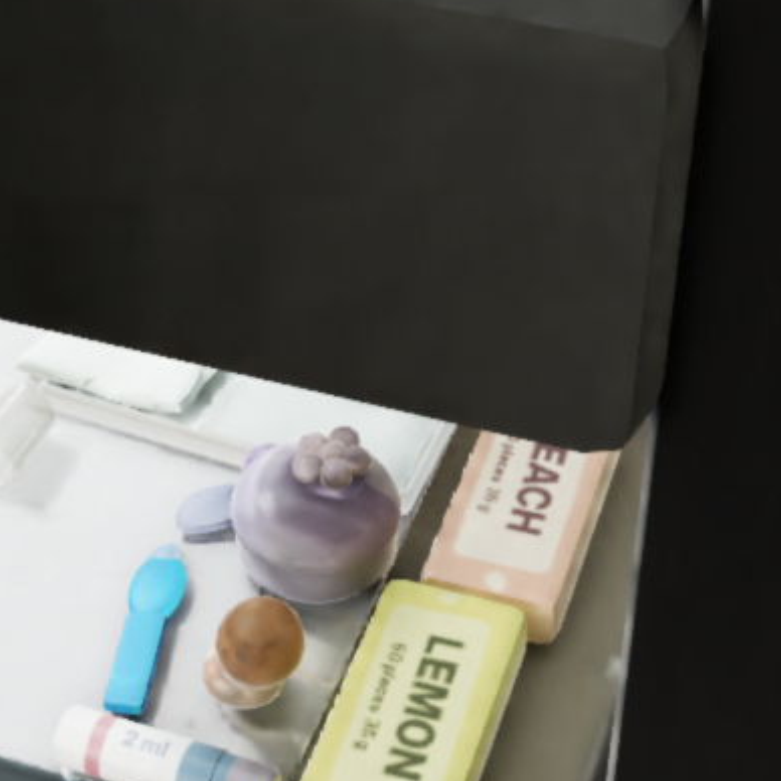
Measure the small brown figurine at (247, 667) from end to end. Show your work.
Physical size ≈ 3.1 cm
Endpoints: (228, 706), (281, 599)
Size in the image = √((281 - 228)² + (706 - 599)²) = 119 px
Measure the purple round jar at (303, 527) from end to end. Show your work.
Physical size ≈ 5.0 cm
Endpoints: (247, 453), (354, 594)
Size in the image = √((354 - 247)² + (594 - 453)²) = 177 px
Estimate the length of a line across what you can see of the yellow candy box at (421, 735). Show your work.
Physical size ≈ 4.0 cm
Endpoints: (334, 704), (486, 758)
Size in the image = √((486 - 334)² + (758 - 704)²) = 161 px
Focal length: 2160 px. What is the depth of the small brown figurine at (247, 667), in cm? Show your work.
Distance from the camera = focal length · physical size / size in the image = 2160 · 3.1 / 119 = 56.3 cm
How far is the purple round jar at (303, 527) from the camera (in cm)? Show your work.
Distance from the camera = focal length · physical size / size in the image = 2160 · 5.0 / 177 = 61.0 cm
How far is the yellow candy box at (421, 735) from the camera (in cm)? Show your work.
Distance from the camera = focal length · physical size / size in the image = 2160 · 4.0 / 161 = 53.7 cm
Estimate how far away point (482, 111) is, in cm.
25.9
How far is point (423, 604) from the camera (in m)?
0.559
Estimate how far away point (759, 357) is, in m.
0.280
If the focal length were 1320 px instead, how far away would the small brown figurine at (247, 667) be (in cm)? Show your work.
Distance from the camera = focal length · physical size / size in the image = 1320 · 3.1 / 119 = 34.4 cm
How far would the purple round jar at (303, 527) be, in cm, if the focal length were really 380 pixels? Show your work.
Distance from the camera = focal length · physical size / size in the image = 380 · 5.0 / 177 = 10.7 cm
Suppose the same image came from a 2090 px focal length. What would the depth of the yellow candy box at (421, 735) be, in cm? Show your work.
Distance from the camera = focal length · physical size / size in the image = 2090 · 4.0 / 161 = 51.9 cm
